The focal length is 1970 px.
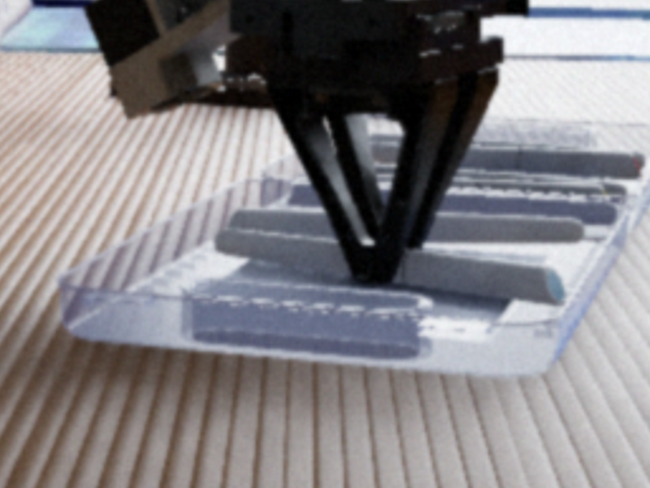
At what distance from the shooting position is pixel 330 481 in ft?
1.543

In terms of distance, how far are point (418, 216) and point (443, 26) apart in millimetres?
75

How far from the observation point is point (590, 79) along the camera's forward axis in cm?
131.2

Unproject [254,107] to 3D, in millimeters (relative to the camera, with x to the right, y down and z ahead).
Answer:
(-41, -79, 1140)

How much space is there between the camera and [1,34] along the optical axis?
59.23 inches

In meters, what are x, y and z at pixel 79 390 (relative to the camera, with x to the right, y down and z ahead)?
(-0.068, 0.041, 0.543)

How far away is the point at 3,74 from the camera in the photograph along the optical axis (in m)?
1.298

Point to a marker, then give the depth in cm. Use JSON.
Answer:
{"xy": [236, 246], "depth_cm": 70.0}

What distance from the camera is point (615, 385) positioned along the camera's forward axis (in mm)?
562

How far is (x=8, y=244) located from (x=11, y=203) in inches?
3.42

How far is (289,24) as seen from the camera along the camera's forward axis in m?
0.641

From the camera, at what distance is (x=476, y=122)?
2.202 ft

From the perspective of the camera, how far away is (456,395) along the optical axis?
0.547 metres

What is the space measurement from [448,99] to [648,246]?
0.153 meters
